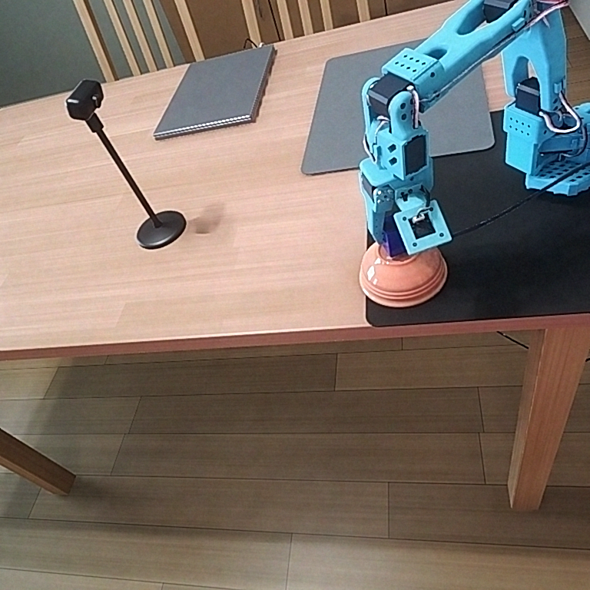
Query: How much farther off is the laptop near (240, 84) than the orange bowl near (422, 272)? Answer in a sentence.
Result: The offset in depth of the laptop near (240, 84) relative to the orange bowl near (422, 272) is 18.8 inches.
Query: How much farther off is the surface at (413, 571) than the surface at (482, 124)? Answer in a sentence.
Result: The offset in depth of the surface at (413, 571) relative to the surface at (482, 124) is 12.1 inches.
Query: How much farther off is the surface at (339, 541) than the surface at (402, 290)? Answer in a sentence.
Result: The offset in depth of the surface at (339, 541) relative to the surface at (402, 290) is 22.6 inches.
